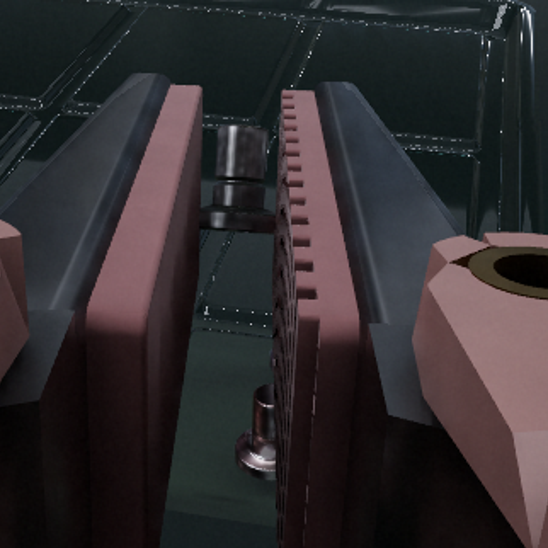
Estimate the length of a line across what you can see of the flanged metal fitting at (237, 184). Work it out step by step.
Physical size ≈ 1.1 cm
Edges: (237, 124), (237, 231)
Size in the image = 231 − 124 = 107 px
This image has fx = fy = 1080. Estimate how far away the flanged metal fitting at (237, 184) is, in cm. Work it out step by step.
Depth = focal length × physical size ÷ size in the image = 1080 × 1.1 ÷ 107 = 11.1 cm
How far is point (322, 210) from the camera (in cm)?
6.9
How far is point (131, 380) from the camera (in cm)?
5.4
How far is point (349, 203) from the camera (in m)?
0.069
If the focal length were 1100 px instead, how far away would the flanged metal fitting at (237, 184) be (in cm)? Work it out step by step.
Depth = focal length × physical size ÷ size in the image = 1100 × 1.1 ÷ 107 = 11.3 cm
